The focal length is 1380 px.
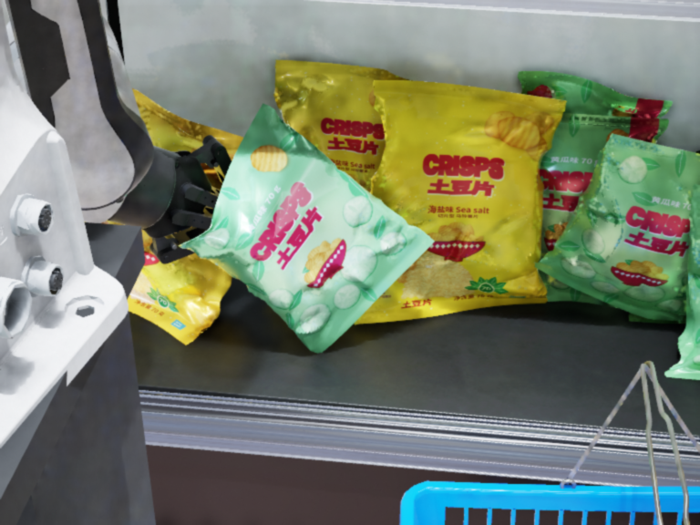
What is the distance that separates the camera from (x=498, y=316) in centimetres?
134.7

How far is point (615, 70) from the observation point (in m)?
1.351

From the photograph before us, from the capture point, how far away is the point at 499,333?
52.17 inches

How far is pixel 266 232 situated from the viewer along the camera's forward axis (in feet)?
3.926

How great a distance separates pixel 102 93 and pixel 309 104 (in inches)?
16.17

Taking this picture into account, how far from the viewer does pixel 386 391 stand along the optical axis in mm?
1255

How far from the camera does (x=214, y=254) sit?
1210 mm

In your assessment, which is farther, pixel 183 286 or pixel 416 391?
pixel 183 286

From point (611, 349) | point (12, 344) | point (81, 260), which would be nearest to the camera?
point (12, 344)

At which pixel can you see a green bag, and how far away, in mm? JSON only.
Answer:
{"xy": [312, 266], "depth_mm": 1223}

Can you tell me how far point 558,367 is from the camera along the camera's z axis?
128.0cm

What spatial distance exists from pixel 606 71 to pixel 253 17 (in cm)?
35.2

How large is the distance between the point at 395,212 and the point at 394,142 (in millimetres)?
81

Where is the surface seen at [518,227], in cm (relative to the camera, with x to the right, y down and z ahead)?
(15.9, -3.3, 130.5)

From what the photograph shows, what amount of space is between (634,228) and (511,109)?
0.550 feet

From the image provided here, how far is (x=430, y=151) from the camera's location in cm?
128.5

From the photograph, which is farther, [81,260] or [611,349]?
[611,349]

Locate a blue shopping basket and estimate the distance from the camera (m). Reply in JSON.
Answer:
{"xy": [433, 504], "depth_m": 1.170}

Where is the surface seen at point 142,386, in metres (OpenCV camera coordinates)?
(-0.190, 0.114, 1.267)
